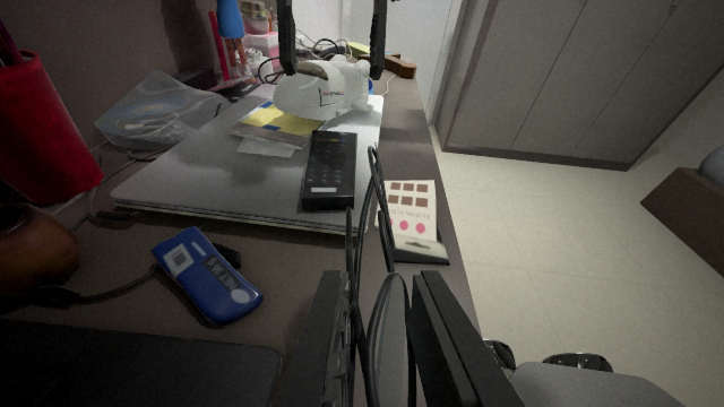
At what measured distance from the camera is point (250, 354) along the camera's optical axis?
0.150 metres

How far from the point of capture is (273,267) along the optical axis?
211 mm

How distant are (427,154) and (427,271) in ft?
1.020

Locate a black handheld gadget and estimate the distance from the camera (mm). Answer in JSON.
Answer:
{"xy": [324, 188], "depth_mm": 233}

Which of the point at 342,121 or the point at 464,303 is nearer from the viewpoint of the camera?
the point at 464,303

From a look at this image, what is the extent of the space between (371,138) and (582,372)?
764 mm

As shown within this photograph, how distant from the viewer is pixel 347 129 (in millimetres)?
367

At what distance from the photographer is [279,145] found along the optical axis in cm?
31.7

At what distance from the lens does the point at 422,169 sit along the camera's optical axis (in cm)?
34.3

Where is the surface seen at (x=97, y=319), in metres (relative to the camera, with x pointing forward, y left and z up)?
(0.172, 0.184, -0.081)

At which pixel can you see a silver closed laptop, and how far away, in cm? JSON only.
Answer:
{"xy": [260, 182], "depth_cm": 25.9}

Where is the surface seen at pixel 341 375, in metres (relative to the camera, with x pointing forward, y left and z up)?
(0.051, 0.004, -0.036)

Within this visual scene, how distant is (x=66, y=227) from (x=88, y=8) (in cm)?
30.8

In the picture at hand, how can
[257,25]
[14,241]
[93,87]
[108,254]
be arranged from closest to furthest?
[14,241], [108,254], [93,87], [257,25]

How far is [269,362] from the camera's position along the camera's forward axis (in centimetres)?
14.8

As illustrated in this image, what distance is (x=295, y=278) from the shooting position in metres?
0.205

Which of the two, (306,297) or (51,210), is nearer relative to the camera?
(306,297)

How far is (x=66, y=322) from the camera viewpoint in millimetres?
169

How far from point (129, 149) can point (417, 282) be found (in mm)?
416
